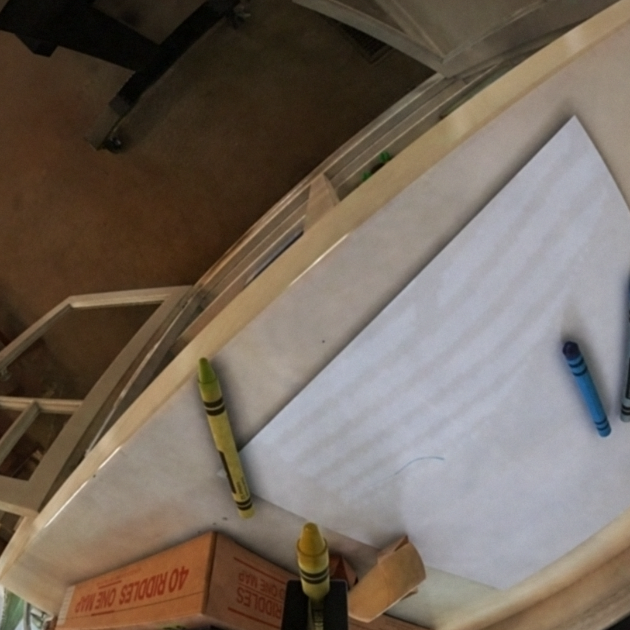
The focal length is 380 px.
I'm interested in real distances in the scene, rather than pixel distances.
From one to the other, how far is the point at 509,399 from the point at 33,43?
140.5 centimetres

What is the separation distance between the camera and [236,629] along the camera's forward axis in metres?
0.15

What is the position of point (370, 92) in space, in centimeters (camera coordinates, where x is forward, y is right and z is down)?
(101.5, 16.1, -68.5)

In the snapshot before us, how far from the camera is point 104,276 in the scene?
1260mm

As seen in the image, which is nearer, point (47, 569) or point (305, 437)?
point (305, 437)

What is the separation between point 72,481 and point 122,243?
3.828ft

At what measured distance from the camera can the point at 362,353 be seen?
0.14 meters

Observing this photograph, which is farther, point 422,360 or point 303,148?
point 303,148

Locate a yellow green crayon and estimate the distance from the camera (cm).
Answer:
(213, 408), 14.2 cm

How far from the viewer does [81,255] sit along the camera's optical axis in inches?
48.13

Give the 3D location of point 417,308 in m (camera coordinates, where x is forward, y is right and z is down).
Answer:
(0.133, 0.037, -0.002)

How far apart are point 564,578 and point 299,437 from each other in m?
0.35

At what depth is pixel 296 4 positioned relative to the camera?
0.89 m

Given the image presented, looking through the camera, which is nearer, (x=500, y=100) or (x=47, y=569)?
(x=500, y=100)

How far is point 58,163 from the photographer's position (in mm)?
1074

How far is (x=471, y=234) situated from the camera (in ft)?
0.40

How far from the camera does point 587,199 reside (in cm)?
11.3

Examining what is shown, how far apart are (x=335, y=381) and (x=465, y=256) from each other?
6.8 cm
